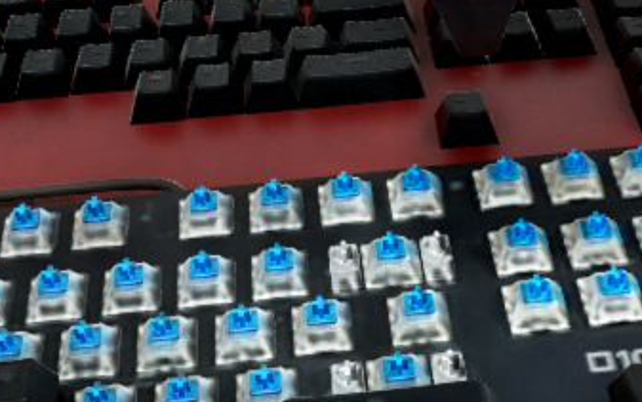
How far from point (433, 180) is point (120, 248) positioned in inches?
3.37

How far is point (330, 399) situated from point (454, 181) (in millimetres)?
91

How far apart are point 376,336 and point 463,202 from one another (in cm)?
5.1

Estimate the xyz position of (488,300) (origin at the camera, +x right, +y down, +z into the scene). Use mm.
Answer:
(42, 25, 308)

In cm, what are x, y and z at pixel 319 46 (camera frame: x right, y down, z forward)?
(-0.1, -5.2, 41.2)

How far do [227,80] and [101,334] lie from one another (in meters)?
0.122

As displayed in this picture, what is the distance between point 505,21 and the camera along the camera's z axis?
34.0 cm

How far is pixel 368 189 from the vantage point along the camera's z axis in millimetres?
338

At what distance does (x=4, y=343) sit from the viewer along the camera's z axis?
0.297 metres

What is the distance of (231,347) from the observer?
29.8 cm

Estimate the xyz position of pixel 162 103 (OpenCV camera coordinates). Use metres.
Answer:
(-0.051, -0.031, 0.399)

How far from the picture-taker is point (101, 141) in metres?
0.396

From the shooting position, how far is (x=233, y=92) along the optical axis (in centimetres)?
40.0

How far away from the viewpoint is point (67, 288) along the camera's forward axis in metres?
0.313

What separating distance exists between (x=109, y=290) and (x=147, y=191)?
0.217 feet

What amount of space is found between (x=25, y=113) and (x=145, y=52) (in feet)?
0.146

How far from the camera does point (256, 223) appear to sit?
0.331m

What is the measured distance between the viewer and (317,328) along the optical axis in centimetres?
29.8
